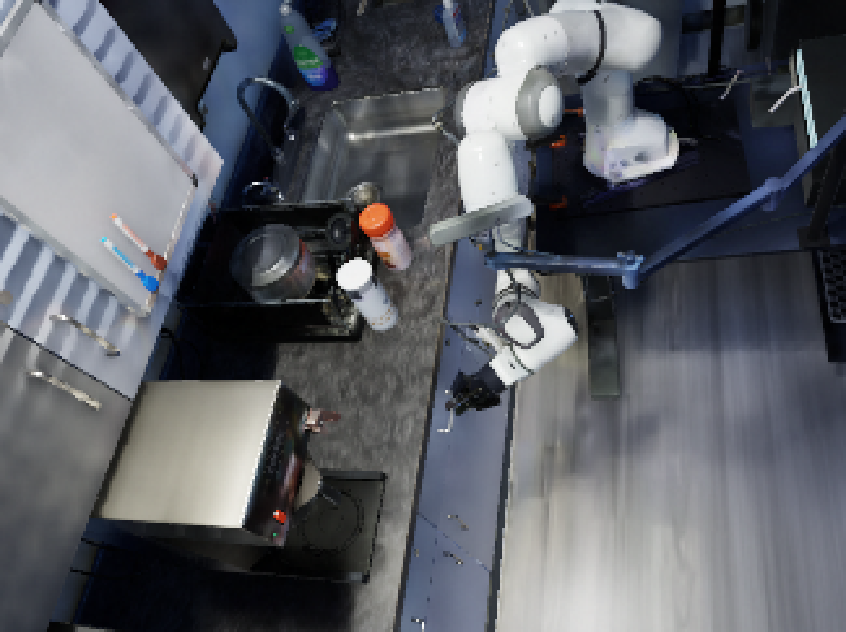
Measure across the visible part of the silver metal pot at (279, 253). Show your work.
Actual span ≈ 22.8 cm
Edge pixels: (229, 263), (335, 263)
Span in pixels = 335 − 229 = 106 px
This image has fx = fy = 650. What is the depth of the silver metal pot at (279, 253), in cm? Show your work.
Distance = focal length × actual span / span in pixels = 650 × 22.8 / 106 = 139.8 cm
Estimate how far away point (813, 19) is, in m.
2.229
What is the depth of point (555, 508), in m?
2.067
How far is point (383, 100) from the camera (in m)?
1.920
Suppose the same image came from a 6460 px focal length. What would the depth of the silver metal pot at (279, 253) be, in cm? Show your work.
Distance = focal length × actual span / span in pixels = 6460 × 22.8 / 106 = 1389.5 cm
